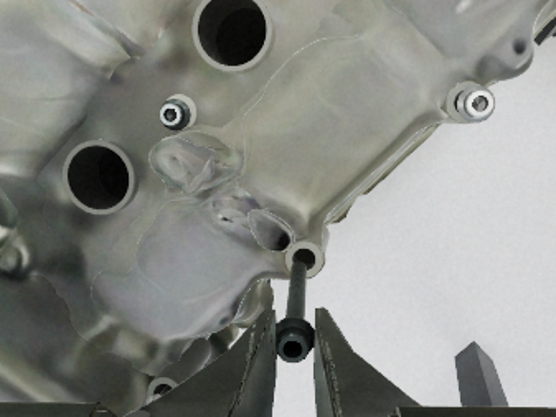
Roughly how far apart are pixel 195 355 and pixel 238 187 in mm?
90

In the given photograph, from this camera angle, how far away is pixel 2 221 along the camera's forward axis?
207 mm

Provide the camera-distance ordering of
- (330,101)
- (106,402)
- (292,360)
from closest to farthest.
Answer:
(292,360) < (330,101) < (106,402)

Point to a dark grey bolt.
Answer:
[302, 337]

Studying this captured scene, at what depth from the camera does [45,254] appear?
22.2 centimetres

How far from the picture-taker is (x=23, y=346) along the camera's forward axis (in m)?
0.192

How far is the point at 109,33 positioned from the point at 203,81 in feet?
0.125

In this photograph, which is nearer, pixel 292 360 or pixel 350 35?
pixel 292 360

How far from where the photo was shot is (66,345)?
204 mm

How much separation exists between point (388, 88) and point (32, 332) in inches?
6.15

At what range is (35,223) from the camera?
229mm

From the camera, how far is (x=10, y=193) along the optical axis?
22.5cm

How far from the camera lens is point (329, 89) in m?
0.186

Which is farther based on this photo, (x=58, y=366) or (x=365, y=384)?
(x=58, y=366)

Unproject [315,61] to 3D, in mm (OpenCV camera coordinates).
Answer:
(13, -51, 186)

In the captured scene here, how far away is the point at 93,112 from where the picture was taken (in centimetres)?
22.3

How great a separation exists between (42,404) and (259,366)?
0.077 metres

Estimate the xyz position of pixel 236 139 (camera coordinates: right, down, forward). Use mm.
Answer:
(-15, -26, 203)
